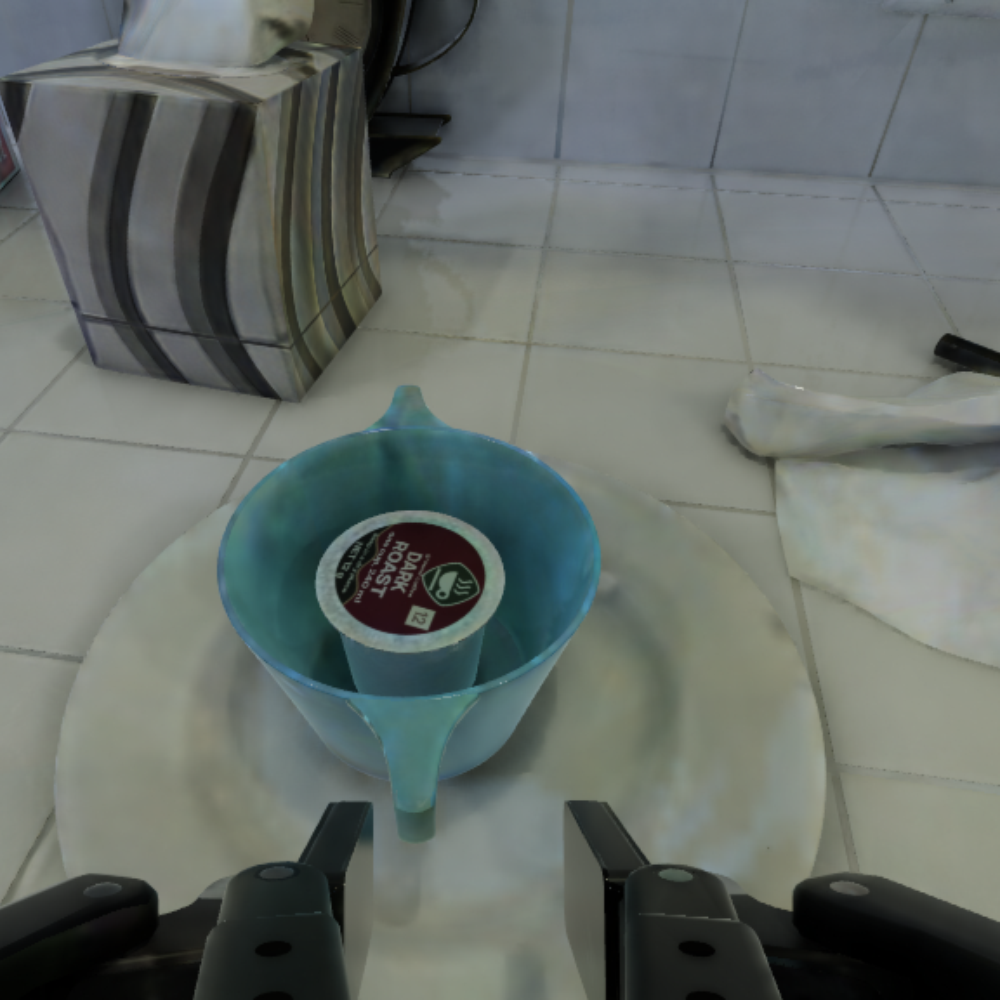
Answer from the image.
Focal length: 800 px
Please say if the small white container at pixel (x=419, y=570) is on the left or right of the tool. left
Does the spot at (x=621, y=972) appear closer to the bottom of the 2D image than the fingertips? yes
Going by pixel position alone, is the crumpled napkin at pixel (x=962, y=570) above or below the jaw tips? above
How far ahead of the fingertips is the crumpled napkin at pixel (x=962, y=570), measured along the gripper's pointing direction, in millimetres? 146 mm
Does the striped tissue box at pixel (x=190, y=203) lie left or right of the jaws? left
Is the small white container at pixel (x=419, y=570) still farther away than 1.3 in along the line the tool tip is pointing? yes
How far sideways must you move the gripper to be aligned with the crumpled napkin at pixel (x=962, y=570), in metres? 0.182 m to the right
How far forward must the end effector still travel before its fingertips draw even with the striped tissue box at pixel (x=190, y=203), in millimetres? 158 mm
